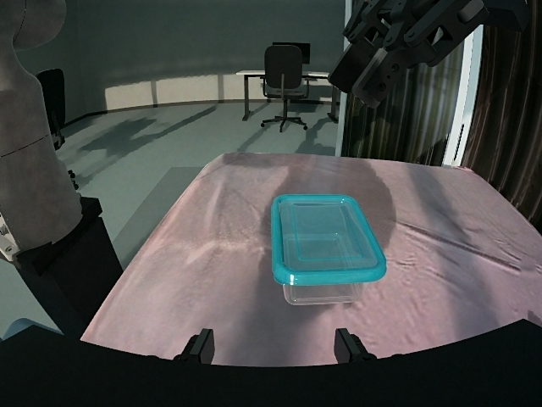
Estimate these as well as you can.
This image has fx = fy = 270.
Camera-to-spot at pixel (x=26, y=204) range? Don't use digits.
Two hundred fifty-five millimetres.
Camera-to-spot at pixel (x=39, y=161) range? Don't use digits.
Two hundred sixty-one millimetres.
Camera-to-turquoise-rimmed lid located at (x=352, y=251) range? Don't use digits.
Two hundred forty-five millimetres.
Camera-to-spot at pixel (x=58, y=287) range? Don't use digits.
Two hundred ninety millimetres.
